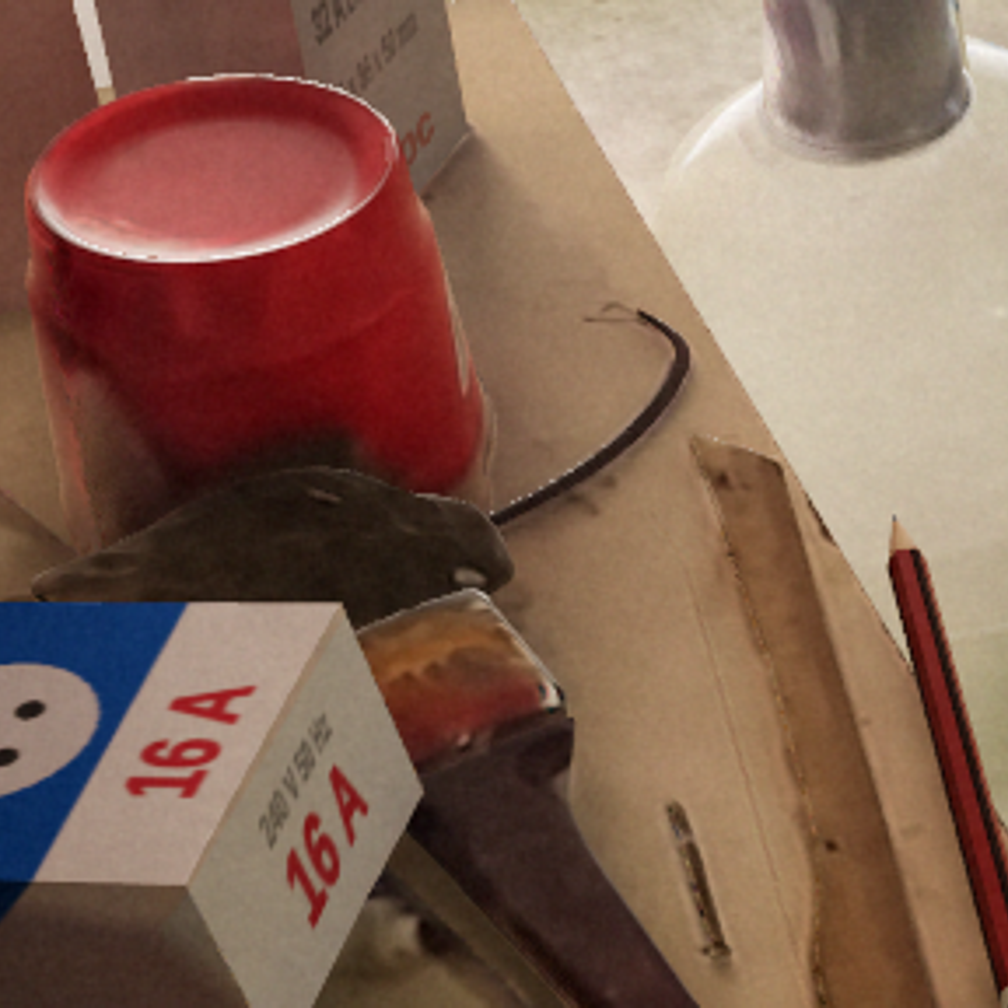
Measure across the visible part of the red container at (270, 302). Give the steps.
Actual size ≈ 8.6 cm
Edge pixels: (31, 328), (451, 284)
Apparent size = sqrt((451 - 31)^2 + (328 - 284)^2) = 422 px
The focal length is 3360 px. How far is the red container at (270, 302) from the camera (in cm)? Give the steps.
Distance = focal length * actual size / apparent size = 3360 * 8.6 / 422 = 68.5 cm
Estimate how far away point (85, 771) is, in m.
0.552
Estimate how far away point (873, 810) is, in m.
0.624
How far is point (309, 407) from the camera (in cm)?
66.6
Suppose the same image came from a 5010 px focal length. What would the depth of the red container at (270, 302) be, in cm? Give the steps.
Distance = focal length * actual size / apparent size = 5010 * 8.6 / 422 = 102.1 cm
